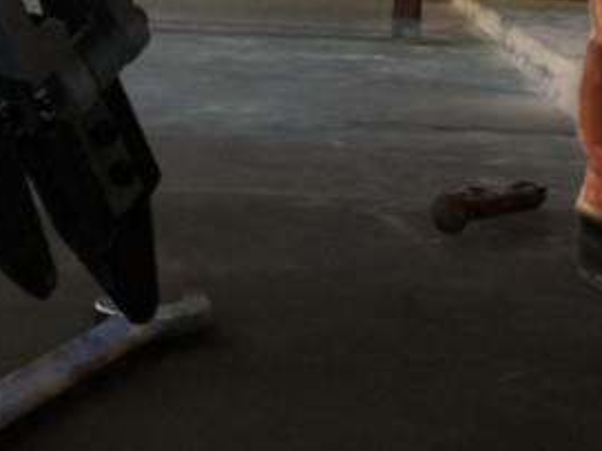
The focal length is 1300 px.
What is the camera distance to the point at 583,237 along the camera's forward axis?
1.552ft

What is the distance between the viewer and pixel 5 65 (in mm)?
212

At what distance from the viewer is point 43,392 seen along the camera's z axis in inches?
13.32

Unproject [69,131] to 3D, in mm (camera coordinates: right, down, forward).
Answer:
(-42, -17, 239)

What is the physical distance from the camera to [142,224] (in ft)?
0.883

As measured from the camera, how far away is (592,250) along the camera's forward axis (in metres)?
0.469

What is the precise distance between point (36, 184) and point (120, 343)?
0.133 m

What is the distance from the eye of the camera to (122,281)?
26.9 centimetres

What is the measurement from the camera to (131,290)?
273mm

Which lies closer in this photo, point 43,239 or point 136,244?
point 136,244

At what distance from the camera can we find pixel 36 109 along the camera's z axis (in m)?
0.224

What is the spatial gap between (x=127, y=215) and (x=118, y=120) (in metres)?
0.023

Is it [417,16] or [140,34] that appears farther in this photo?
[417,16]

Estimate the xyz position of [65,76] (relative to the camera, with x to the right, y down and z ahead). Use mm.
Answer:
(-40, -25, 220)

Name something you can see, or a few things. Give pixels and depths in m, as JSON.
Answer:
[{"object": "rusty bolt", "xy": [459, 213], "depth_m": 0.529}]

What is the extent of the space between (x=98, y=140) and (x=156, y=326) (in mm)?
157

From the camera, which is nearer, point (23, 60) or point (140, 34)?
point (23, 60)

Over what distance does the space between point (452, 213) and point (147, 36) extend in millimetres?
310
